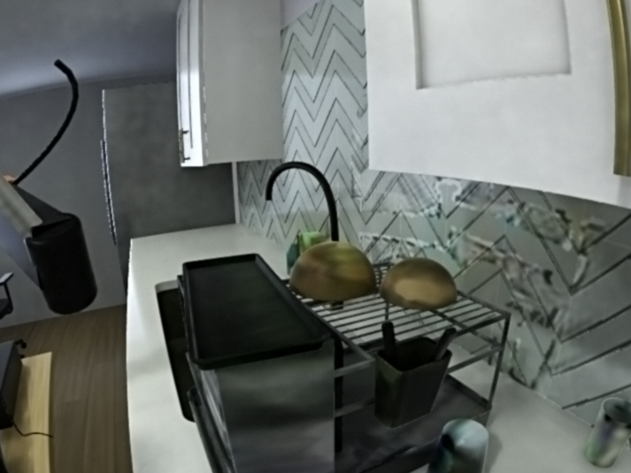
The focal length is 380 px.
[request] From the camera's point of view, is the bowl seen at (426,289) or the cutlery cup seen at (418,387) farther away?
[reply] The bowl
[request] Could you tell me the width of the bowl seen at (426,289)? (Unit: inches)
[reply] 3.8 inches
